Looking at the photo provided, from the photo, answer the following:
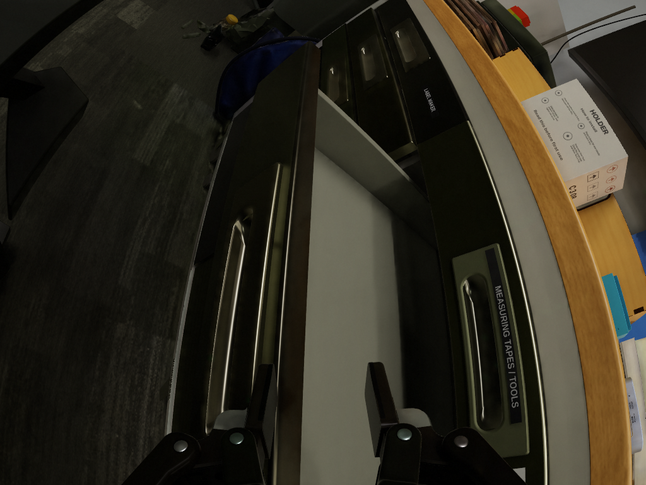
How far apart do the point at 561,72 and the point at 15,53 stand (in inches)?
70.70

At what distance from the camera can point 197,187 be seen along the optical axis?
1108mm

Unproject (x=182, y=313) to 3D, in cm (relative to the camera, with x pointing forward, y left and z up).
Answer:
(73.3, 33.8, -17.1)

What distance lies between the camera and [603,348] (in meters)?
0.193

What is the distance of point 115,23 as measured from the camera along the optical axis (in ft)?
3.165

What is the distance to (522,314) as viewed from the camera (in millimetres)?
258

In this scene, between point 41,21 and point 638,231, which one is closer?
point 41,21

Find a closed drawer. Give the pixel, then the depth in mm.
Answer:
[424,89], 471 mm

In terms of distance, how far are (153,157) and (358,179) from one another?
2.802 feet

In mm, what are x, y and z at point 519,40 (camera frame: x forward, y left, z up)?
(622, -499, 513)

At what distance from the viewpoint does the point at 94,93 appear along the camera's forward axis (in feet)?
2.801

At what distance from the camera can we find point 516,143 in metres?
0.326

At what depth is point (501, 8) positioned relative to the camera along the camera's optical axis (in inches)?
26.97

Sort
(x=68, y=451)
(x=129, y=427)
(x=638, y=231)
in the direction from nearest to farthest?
(x=68, y=451) → (x=129, y=427) → (x=638, y=231)

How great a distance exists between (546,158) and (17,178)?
0.510m

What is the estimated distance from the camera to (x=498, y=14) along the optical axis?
2.262 feet

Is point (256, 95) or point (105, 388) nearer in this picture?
point (256, 95)

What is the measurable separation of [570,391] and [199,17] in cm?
198.3
